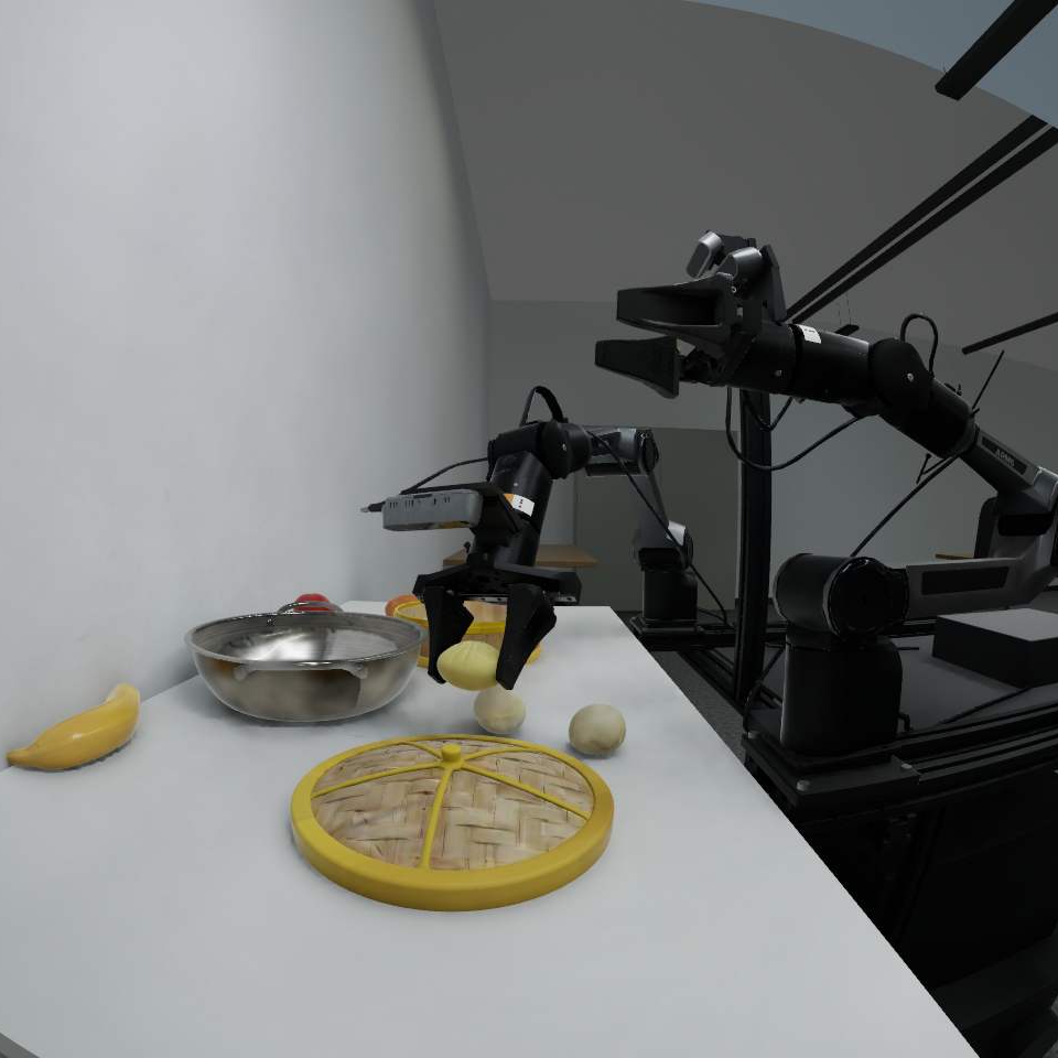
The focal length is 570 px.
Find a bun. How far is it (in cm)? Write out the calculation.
Position in the image: (610, 733)
Edge pixels: (568, 729), (625, 729)
Size in pixels = 625 - 568 = 57 px
Real size ~ 4.9 cm
Depth = focal length * real size / size in pixels = 570 * 4.9 / 57 = 49.0 cm
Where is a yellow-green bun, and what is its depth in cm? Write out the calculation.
Position in the image: (471, 669)
Edge pixels: (437, 665), (497, 665)
Size in pixels = 497 - 437 = 60 px
Real size ~ 4.5 cm
Depth = focal length * real size / size in pixels = 570 * 4.5 / 60 = 42.8 cm
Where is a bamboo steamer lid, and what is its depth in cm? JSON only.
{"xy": [492, 852], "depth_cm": 28.3}
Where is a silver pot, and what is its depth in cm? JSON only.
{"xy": [326, 662], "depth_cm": 46.4}
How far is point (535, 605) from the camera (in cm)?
42.6
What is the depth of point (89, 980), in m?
0.151
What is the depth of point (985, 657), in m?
0.619
